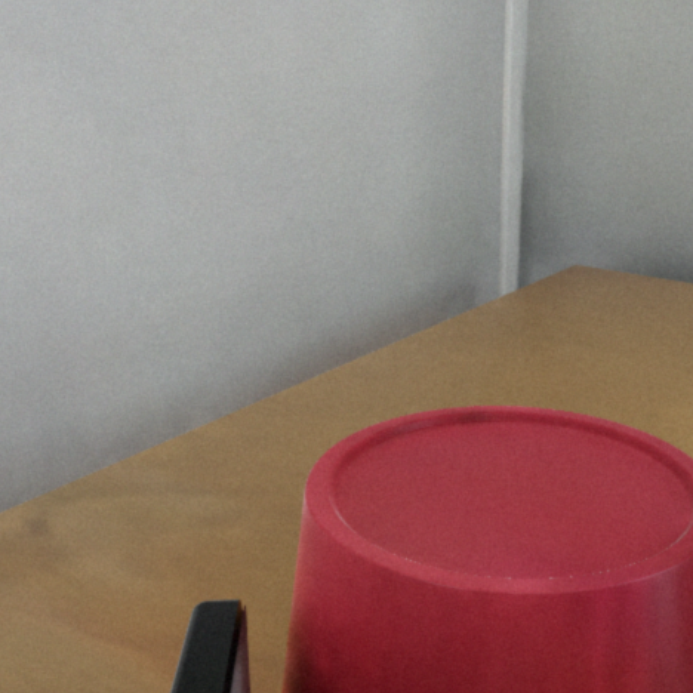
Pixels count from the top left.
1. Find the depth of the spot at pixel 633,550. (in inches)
5.2 inches
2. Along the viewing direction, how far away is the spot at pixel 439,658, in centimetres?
12.6 centimetres
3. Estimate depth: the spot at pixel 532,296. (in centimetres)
51.9 centimetres
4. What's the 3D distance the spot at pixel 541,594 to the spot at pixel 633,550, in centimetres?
1.7 centimetres
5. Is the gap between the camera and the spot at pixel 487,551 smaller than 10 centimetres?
no
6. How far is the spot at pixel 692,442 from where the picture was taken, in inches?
13.9 inches
